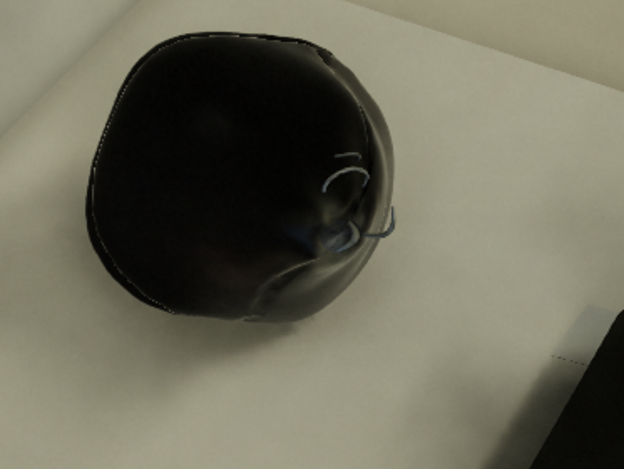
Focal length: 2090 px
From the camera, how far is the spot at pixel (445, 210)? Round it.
44 centimeters.
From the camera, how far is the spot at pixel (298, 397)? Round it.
39 centimeters.
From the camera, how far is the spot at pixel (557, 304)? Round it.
42 centimeters.
